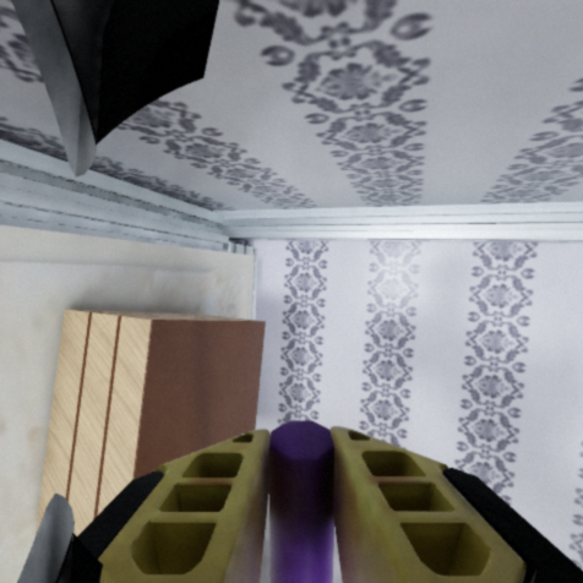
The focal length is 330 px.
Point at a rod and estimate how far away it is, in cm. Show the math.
Pixel: (297, 559)
Edges: (269, 504), (333, 504)
Apparent span = 333 - 269 = 64 px
Actual span ≈ 1.7 cm
Depth = focal length × actual span / apparent span = 330 × 1.7 / 64 = 8.8 cm
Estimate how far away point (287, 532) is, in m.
0.085
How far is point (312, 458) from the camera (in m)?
0.081
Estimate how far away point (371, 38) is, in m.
0.131
